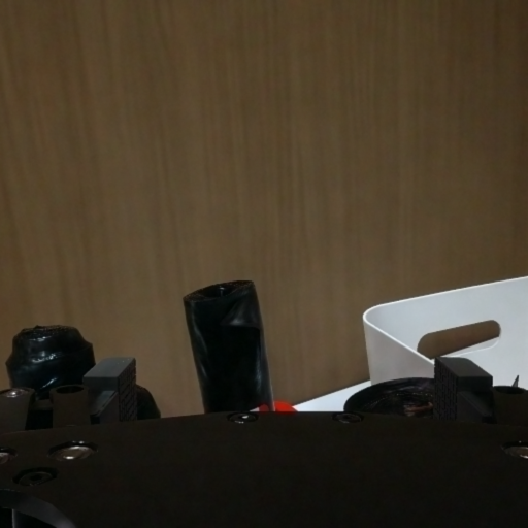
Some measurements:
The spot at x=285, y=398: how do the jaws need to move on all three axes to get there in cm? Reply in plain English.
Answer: Move the gripper 1.4 cm right, 12.6 cm down and 40.8 cm forward.
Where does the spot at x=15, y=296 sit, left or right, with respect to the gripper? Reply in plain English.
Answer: left
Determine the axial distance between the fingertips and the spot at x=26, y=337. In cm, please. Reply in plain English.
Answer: 14.5 cm ahead.
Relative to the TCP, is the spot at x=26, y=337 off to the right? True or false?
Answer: false
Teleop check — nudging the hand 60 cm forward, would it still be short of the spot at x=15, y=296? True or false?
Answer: false
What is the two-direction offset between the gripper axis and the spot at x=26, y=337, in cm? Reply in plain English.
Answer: The in-plane displacement from the gripper axis to the spot at x=26, y=337 amounts to 11.9 cm left and 1.5 cm down.
